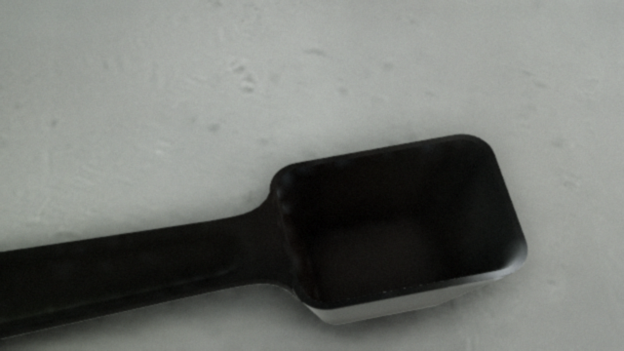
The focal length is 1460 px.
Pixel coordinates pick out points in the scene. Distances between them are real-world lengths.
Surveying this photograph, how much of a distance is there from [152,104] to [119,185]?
0.029 m

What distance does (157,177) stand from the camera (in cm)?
38.3

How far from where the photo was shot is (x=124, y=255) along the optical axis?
0.351 m

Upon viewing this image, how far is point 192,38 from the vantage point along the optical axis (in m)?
0.415

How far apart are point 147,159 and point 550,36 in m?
0.131

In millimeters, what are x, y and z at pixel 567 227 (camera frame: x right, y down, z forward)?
(69, 14, 392)

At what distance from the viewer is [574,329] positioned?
37.2cm

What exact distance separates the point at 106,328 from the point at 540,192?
125 millimetres

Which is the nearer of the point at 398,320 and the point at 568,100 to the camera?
the point at 398,320

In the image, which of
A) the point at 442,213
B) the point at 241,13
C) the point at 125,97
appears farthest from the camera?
the point at 241,13

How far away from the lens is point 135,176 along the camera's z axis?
0.382 m

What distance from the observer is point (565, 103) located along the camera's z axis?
1.380 feet

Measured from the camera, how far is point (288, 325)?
0.360 m

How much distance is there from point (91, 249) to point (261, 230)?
0.041 meters

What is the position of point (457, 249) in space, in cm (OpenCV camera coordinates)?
(3.6, 1.8, 36.4)

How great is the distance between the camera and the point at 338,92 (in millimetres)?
411

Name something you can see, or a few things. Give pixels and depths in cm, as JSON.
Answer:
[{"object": "small black scoop", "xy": [456, 202], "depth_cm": 36.9}]
